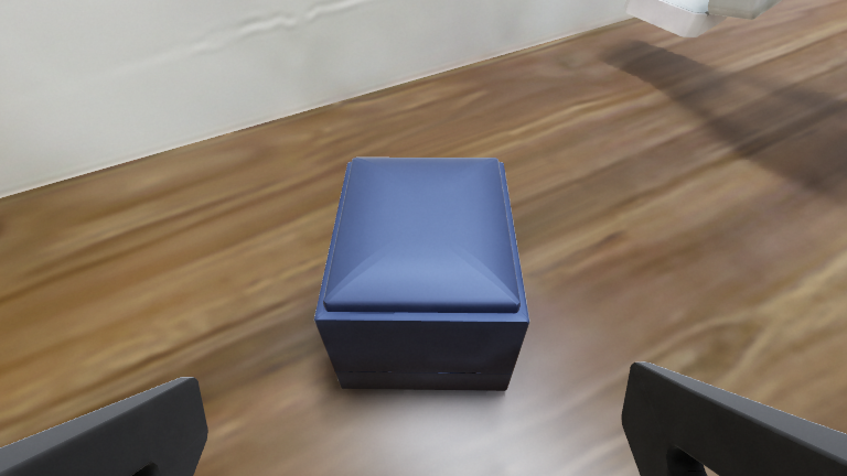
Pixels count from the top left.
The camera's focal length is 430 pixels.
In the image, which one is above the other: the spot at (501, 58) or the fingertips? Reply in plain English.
The spot at (501, 58) appears above the fingertips in the image.
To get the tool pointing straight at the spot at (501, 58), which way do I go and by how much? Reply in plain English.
6 centimetres right and 8 centimetres up in the gripper's own frame.
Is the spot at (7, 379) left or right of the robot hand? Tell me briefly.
Going by the photo, left.
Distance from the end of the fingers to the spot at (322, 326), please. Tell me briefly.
approx 4 centimetres
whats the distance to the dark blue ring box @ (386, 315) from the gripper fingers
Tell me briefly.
Something like 3 centimetres.
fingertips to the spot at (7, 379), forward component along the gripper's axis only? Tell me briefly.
6 centimetres ahead.
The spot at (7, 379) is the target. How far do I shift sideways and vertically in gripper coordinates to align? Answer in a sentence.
The sideways and vertical offset from the gripper's axis to the spot at (7, 379) is 15 centimetres left and 4 centimetres down.
